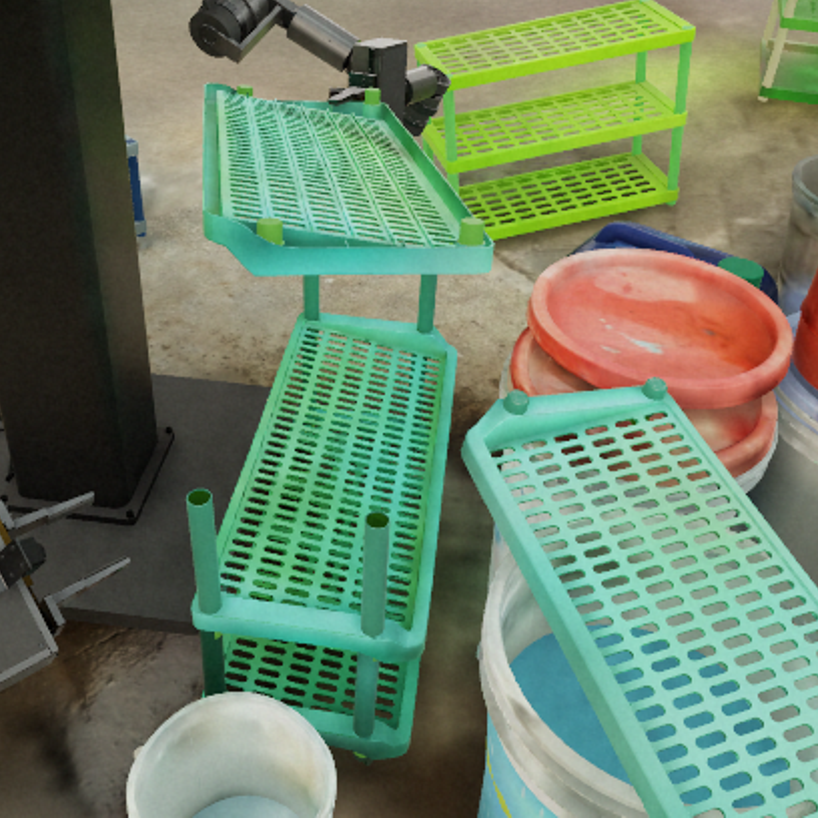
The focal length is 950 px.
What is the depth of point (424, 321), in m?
1.346
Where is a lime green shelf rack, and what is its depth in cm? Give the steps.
Location: (624, 11)
Edges: (545, 18), (585, 220)
Apparent span = sqrt((585 - 545)^2 + (220 - 18)^2) = 206 px
Real span ≈ 43.5 cm
Depth = focal length * real span / apparent span = 950 * 43.5 / 206 = 200.6 cm
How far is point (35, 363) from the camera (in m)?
1.177
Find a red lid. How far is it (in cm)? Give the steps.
Location: (668, 305)
Edges: (531, 294), (789, 359)
Apparent span = sqrt((789 - 531)^2 + (359 - 294)^2) = 266 px
Real span ≈ 30.4 cm
Depth = focal length * real span / apparent span = 950 * 30.4 / 266 = 108.6 cm
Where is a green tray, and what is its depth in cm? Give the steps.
Location: (237, 147)
Edges: (202, 179), (447, 179)
Apparent span = 447 - 202 = 245 px
Real span ≈ 24.4 cm
Depth = focal length * real span / apparent span = 950 * 24.4 / 245 = 94.6 cm
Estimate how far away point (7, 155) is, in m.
1.016
